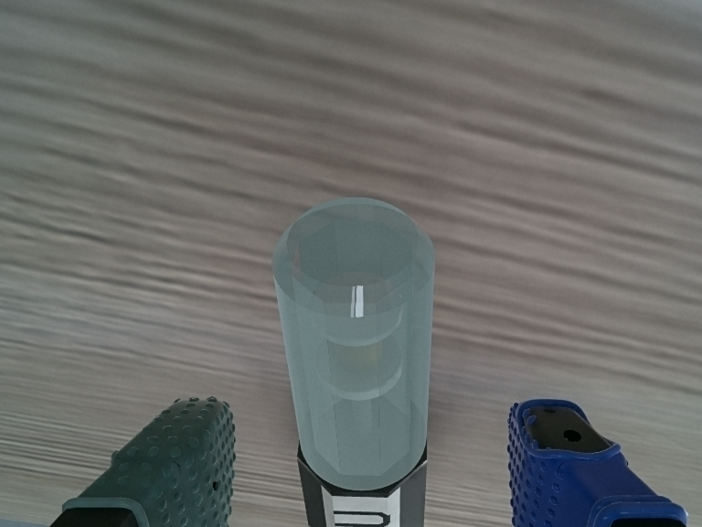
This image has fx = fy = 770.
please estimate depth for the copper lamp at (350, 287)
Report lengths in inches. 4.7in
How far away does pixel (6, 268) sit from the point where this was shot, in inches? 6.3in
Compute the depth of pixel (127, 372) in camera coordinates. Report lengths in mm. 183mm
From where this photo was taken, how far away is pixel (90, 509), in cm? 10.3cm
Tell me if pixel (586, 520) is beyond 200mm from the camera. nope
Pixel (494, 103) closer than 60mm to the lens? nope
